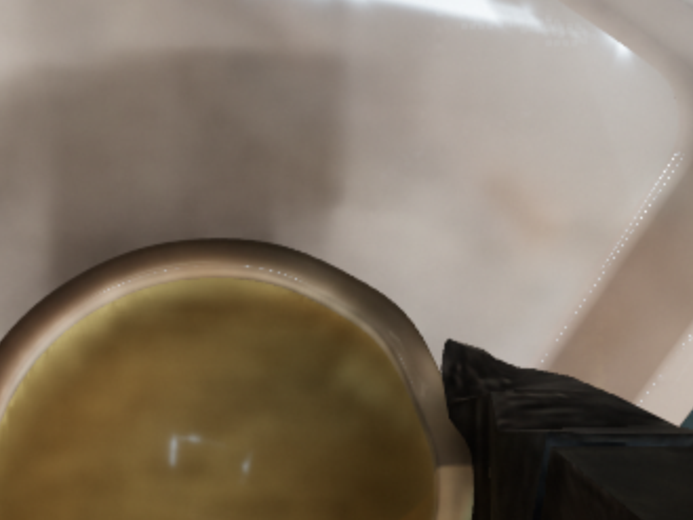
What's the z-distance of the spot at (159, 148) from the camera? Tell me briefly.
Approximately 0.162 m.
What's the z-distance of the spot at (405, 249) from the camera? Tell me briefly.
Approximately 0.172 m.
What's the z-distance of the spot at (413, 371) from the camera? Tell me briefly.
Approximately 0.141 m.
What's the z-distance of the spot at (201, 445) from the camera? Tell me briefly.
Approximately 0.164 m.
